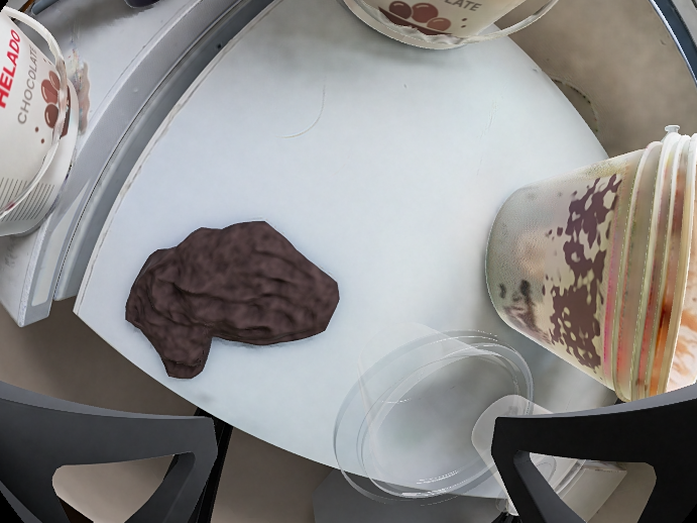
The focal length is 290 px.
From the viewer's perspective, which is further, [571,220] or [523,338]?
[523,338]

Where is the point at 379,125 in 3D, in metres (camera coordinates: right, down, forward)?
(0.026, -0.113, 0.227)

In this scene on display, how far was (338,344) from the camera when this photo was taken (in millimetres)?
240

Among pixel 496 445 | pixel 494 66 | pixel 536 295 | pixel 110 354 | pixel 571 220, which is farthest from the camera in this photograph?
pixel 110 354

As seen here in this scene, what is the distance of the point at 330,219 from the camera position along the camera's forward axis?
0.229m

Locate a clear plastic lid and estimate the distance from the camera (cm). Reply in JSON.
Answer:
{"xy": [448, 410], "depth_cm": 13.8}

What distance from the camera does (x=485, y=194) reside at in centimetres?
25.1

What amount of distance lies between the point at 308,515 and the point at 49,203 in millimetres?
1800

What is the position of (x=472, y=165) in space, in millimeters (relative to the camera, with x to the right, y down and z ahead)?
(115, -89, 245)

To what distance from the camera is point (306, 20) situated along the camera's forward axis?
0.204m

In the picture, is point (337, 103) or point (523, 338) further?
point (523, 338)

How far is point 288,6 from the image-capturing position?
0.199 meters

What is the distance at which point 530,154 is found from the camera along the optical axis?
257 mm

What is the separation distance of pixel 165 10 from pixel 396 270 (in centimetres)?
33.1

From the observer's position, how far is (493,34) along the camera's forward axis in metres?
0.176

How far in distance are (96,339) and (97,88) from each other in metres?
1.282

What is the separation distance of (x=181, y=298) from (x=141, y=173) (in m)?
0.112

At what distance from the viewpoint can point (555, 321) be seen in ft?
0.544
